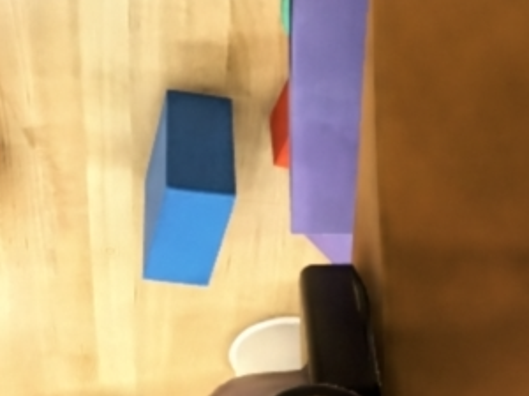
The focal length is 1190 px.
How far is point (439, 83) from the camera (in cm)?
13.7
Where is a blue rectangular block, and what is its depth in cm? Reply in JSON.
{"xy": [182, 242], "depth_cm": 63.3}
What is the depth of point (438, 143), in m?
0.137
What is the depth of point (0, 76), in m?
0.649
